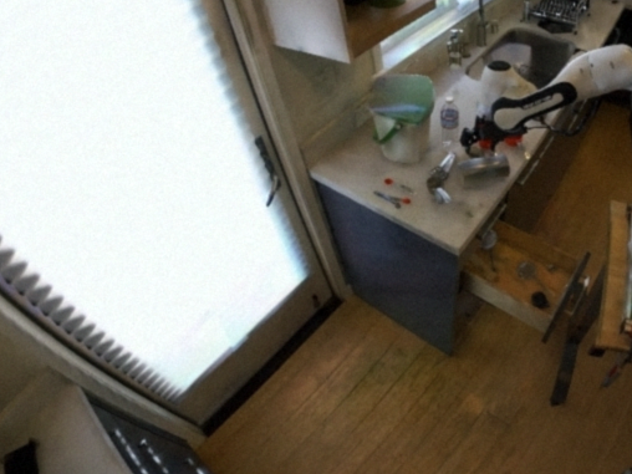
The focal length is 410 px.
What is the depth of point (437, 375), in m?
1.757
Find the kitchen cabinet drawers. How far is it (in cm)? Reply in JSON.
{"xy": [501, 296], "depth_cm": 126.6}
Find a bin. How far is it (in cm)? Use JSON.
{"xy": [401, 107], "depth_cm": 127.2}
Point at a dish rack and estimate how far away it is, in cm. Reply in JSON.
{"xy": [565, 1], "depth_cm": 214.6}
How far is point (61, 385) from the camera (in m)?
0.976
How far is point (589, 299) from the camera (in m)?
1.361
